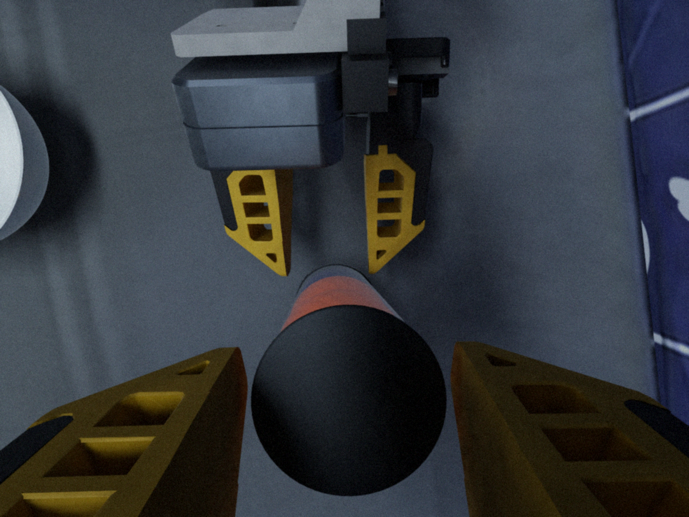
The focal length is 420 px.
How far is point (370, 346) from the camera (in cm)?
8.9
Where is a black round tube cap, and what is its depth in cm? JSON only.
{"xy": [356, 422], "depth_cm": 9.0}
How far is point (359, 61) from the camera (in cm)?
9.8
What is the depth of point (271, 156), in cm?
10.9
